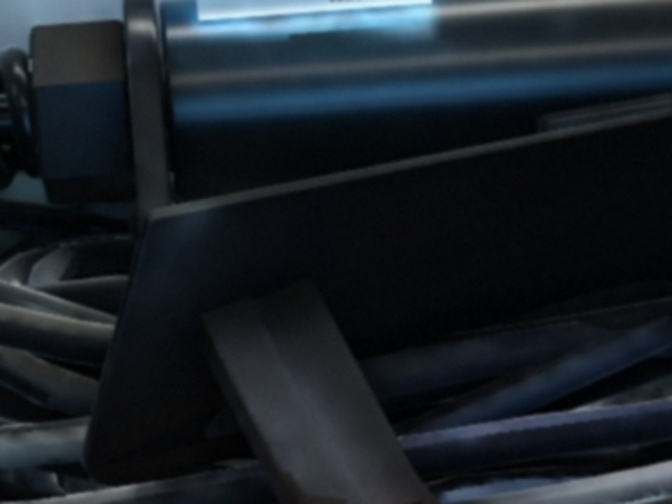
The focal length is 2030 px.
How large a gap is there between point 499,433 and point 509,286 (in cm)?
2.3

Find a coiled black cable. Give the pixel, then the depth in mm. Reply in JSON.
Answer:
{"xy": [9, 336], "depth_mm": 269}

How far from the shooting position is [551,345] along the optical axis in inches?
10.53

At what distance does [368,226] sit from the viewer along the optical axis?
247mm

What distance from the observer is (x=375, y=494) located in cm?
22.7

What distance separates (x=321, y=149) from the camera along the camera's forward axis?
33.1cm

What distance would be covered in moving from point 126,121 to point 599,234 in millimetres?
93

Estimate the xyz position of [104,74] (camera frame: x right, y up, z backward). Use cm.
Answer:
(-3.8, 2.9, -33.0)

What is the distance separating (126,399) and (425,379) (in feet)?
0.130

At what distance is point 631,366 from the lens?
286mm

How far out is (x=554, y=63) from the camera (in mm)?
331

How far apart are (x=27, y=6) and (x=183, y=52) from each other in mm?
68

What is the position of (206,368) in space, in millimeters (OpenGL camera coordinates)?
(-16, -14, -247)

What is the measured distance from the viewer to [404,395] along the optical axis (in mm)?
264

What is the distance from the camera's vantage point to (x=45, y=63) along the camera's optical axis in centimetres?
33.2
